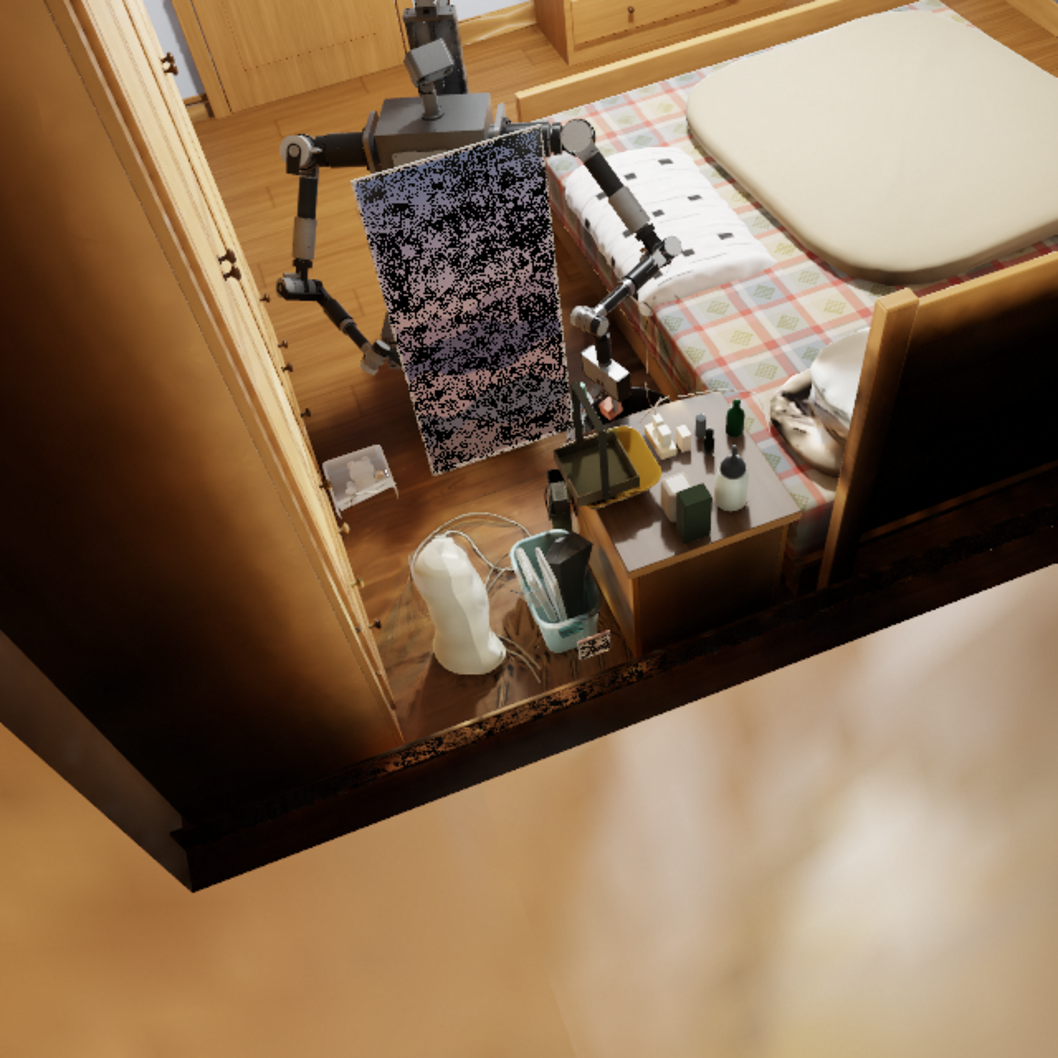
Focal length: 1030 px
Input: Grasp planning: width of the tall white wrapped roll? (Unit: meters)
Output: 0.16 m.
